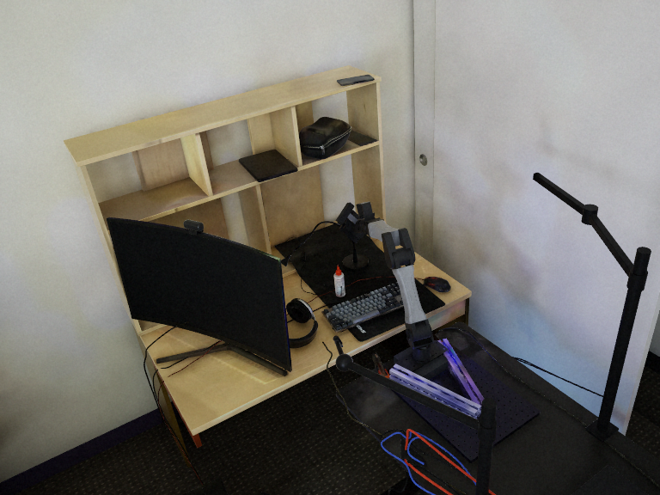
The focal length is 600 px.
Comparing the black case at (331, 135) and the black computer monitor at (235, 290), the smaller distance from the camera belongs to the black computer monitor.
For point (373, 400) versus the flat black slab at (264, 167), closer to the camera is point (373, 400).
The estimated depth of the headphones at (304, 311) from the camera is 2.31 m.
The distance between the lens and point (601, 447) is 1.81 m.
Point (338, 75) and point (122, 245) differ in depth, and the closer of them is point (122, 245).
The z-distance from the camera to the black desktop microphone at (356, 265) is 2.64 m.
